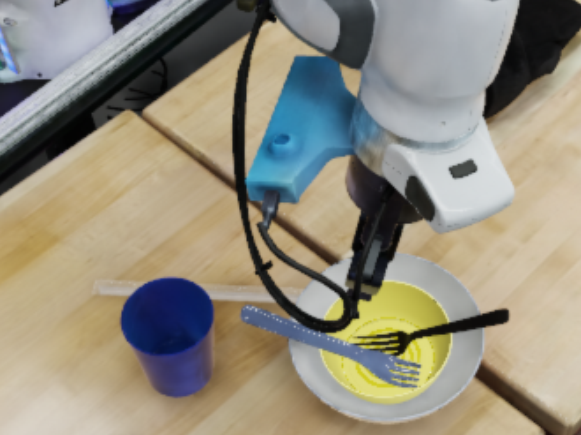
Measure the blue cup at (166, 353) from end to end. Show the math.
Real size: about 11.1 cm
Endpoints: (165, 278), (168, 395)
Size in pixels = sqrt((168 - 165)^2 + (395 - 278)^2) = 117 px
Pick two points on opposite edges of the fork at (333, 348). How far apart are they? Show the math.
Real size: about 17.4 cm
Endpoints: (239, 315), (418, 379)
Size in pixels = sqrt((418 - 239)^2 + (379 - 315)^2) = 190 px
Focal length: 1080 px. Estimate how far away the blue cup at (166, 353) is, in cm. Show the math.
Distance from the camera = focal length * real size / size in pixels = 1080 * 11.1 / 117 = 102.5 cm
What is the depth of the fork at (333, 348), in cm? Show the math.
Distance from the camera = focal length * real size / size in pixels = 1080 * 17.4 / 190 = 98.9 cm
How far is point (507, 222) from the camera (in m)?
1.133
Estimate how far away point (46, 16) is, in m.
1.263
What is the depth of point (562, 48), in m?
1.274
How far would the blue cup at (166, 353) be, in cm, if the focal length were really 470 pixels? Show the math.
Distance from the camera = focal length * real size / size in pixels = 470 * 11.1 / 117 = 44.6 cm
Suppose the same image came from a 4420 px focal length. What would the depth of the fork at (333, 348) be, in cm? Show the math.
Distance from the camera = focal length * real size / size in pixels = 4420 * 17.4 / 190 = 404.8 cm
